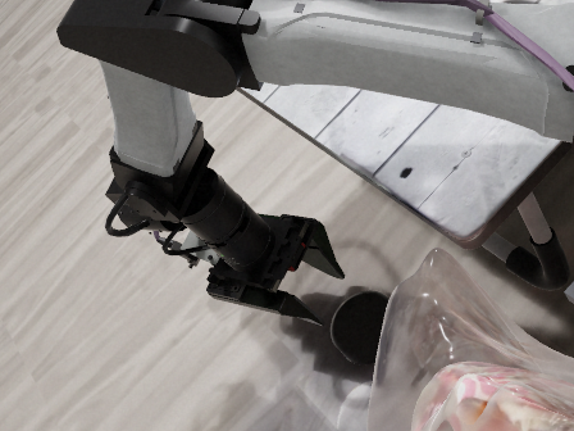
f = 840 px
far object pixel (141, 191) vs pixel (45, 318) - pixel (45, 318)
depth of pixel (51, 91) - 67.0 inches
farther object (pixel (406, 231) | pixel (397, 86)) - pixel (406, 231)
pixel (458, 101) observed depth - 18.9 inches
viewer distance to pixel (511, 87) - 17.6 inches
